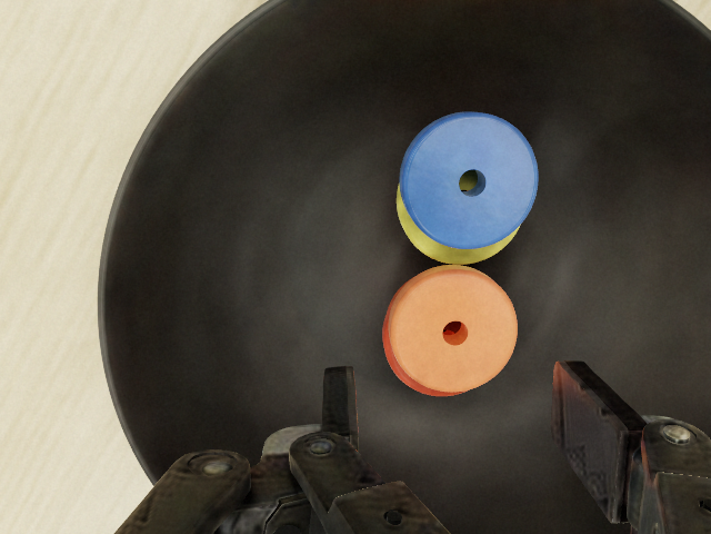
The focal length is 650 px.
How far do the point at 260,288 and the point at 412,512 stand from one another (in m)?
0.129

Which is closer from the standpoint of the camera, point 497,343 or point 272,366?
point 497,343

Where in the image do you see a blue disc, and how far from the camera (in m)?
(466, 140), 0.173 m

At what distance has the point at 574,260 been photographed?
8.48 inches

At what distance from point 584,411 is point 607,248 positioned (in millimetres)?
81

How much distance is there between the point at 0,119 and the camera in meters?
0.201

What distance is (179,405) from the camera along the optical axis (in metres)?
0.182

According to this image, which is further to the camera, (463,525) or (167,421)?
(463,525)

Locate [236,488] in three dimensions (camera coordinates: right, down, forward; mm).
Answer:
(-20, 36, 106)

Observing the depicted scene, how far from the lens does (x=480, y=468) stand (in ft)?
0.714

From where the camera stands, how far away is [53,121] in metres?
0.202

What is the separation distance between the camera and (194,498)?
10.2cm

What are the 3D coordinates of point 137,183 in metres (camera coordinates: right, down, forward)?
(-0.049, -0.019, 0.147)

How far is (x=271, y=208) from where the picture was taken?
206 mm

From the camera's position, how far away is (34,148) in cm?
20.4

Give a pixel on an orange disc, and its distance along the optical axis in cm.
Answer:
[419,327], 18.7 cm

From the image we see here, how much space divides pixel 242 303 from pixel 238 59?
0.084 meters

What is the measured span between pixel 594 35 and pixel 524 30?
0.018 metres

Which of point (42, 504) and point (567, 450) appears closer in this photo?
point (567, 450)
